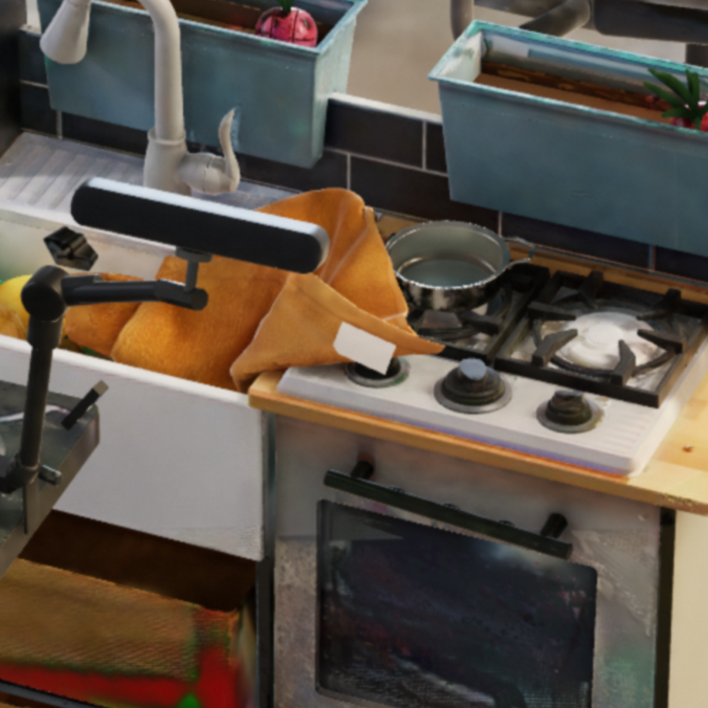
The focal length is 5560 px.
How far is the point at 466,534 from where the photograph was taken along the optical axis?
170.70 inches

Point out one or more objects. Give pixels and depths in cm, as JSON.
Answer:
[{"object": "grey faucet spout", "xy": [58, 40], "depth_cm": 447.7}, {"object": "toy vegetable", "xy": [281, 27], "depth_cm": 446.1}]

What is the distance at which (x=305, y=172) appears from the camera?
14.911ft

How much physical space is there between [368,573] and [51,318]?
657 mm

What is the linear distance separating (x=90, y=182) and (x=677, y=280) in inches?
33.01

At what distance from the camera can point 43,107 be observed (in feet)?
15.149

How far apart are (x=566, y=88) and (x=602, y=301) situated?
0.177m

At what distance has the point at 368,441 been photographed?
4325 mm

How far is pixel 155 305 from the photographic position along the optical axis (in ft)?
14.582

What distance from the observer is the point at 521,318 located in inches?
172.41

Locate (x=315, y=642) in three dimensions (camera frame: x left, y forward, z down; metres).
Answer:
(0.031, 4.454, 0.230)

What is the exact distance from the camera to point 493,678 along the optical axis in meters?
4.414

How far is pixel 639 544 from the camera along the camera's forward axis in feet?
14.025

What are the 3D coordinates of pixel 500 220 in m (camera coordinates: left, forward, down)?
(-0.118, 4.493, -0.108)

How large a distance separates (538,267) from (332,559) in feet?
0.932
